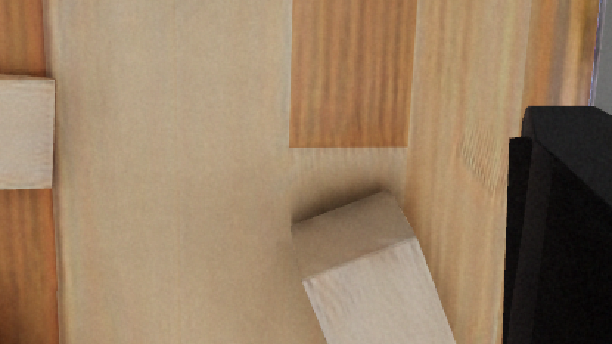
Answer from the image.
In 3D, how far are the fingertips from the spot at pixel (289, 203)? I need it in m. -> 0.132 m.
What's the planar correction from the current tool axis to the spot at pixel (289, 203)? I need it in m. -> Right: 0.011 m, down: 0.061 m.
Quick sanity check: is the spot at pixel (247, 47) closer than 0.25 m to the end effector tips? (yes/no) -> Yes.
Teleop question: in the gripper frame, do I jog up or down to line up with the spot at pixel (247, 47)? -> Down.
